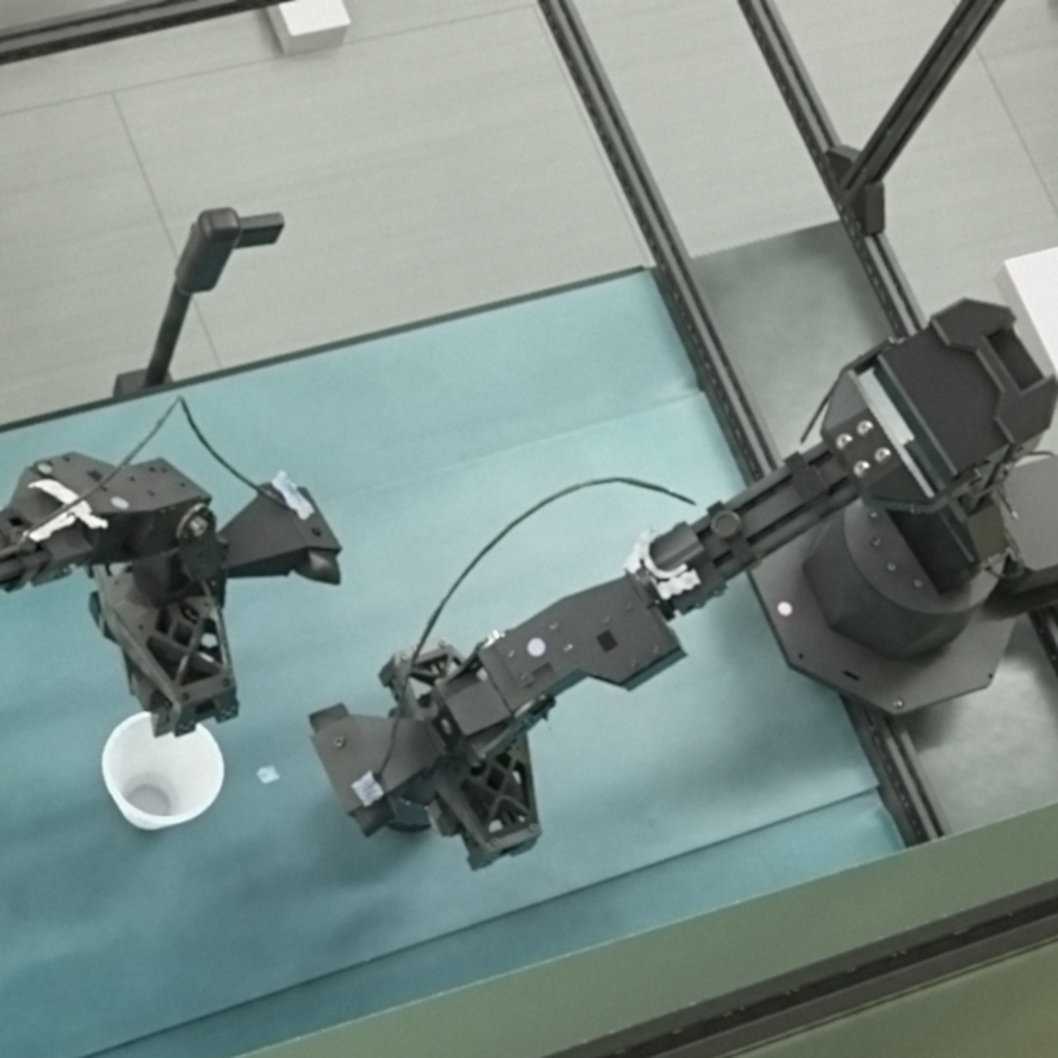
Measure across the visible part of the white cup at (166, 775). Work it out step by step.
Physical size ≈ 8.1 cm
Endpoints: (137, 715), (188, 819)
Apparent size = sqrt((188 - 137)^2 + (819 - 715)^2) = 116 px
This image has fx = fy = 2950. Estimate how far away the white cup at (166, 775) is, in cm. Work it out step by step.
Depth = focal length * physical size / apparent size = 2950 * 8.1 / 116 = 206.0 cm
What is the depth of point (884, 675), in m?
2.170
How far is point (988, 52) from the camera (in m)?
3.396
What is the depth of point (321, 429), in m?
2.204
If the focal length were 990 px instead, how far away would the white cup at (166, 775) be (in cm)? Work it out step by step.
Depth = focal length * physical size / apparent size = 990 * 8.1 / 116 = 69.1 cm
